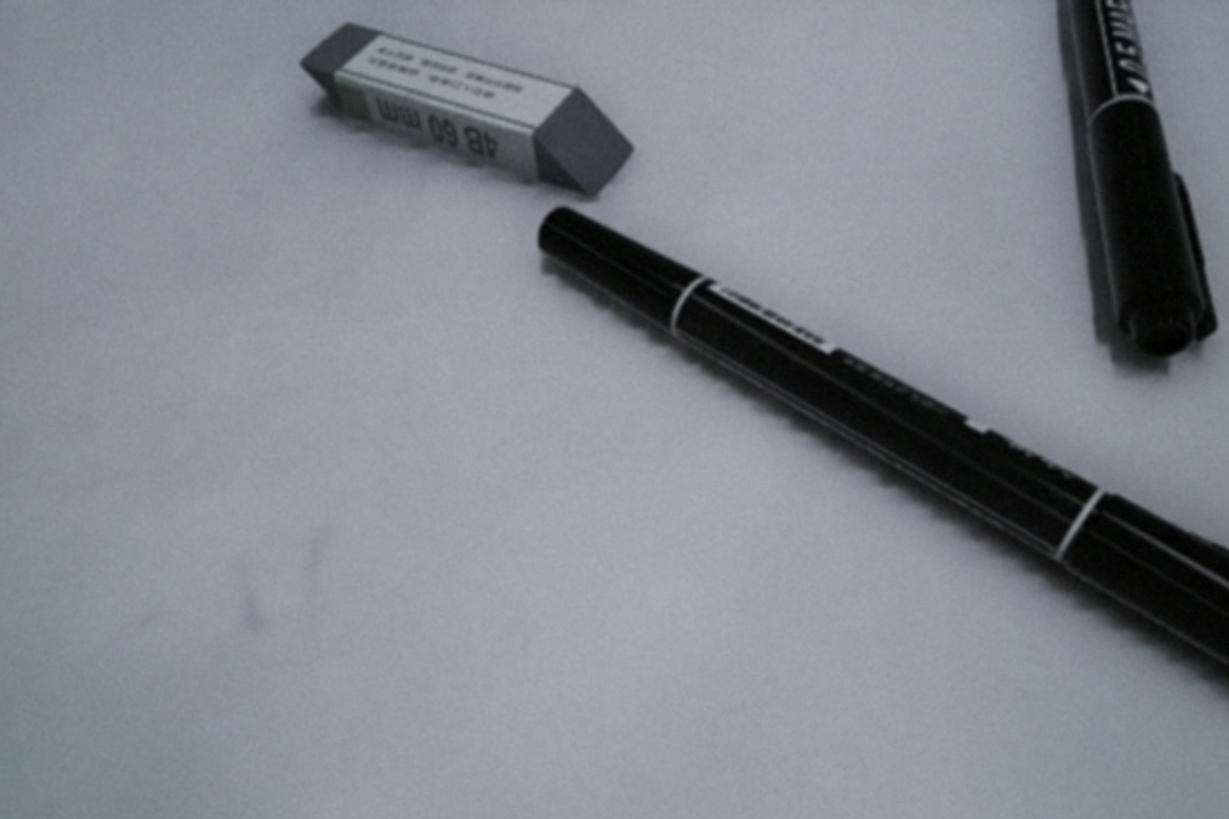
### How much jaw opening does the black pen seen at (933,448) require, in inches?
roughly 0.4 inches

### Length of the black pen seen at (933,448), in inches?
roughly 3.6 inches

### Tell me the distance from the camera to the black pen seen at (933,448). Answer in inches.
roughly 5.1 inches

